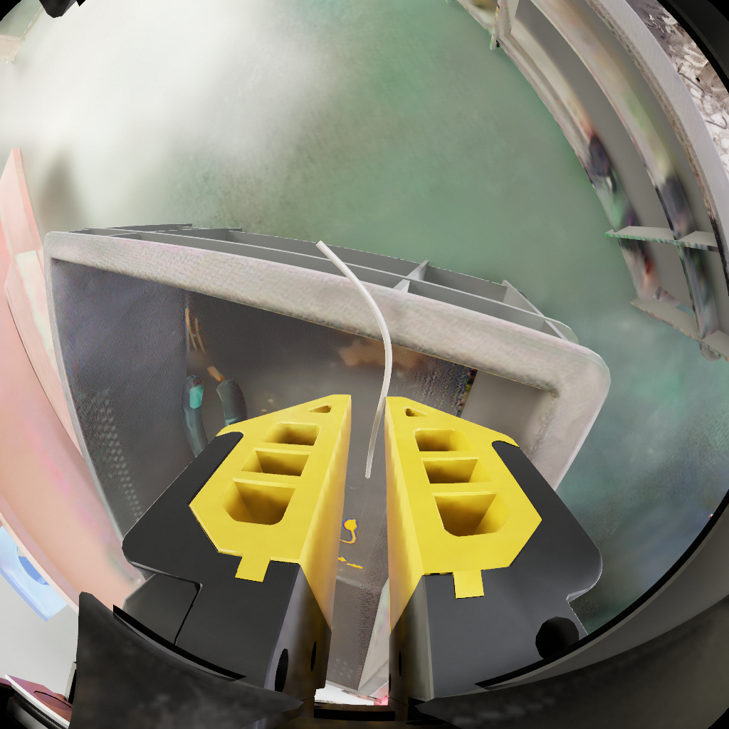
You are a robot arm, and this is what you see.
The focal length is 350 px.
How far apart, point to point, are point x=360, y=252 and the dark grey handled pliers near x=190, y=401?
The distance separating point x=360, y=252 and the dark grey handled pliers near x=190, y=401 is roughly 17.8 centimeters.

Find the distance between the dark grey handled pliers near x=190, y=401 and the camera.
The dark grey handled pliers near x=190, y=401 lies at roughly 25.0 centimeters from the camera.

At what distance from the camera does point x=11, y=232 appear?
The z-distance from the camera to point x=11, y=232 is 26.9 centimeters.

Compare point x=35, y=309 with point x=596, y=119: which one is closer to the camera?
Point x=35, y=309 and point x=596, y=119 differ in depth, and the closer of them is point x=596, y=119.

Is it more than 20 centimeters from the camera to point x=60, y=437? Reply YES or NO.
YES

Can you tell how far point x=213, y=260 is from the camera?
The distance between the lens and point x=213, y=260 is 9.1 centimeters.

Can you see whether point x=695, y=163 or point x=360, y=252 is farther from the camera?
In terms of distance to the camera, between point x=695, y=163 and point x=360, y=252 the larger belongs to point x=360, y=252.

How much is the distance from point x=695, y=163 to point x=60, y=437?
Going straight from point x=695, y=163 to point x=60, y=437 covers 56.8 centimeters.

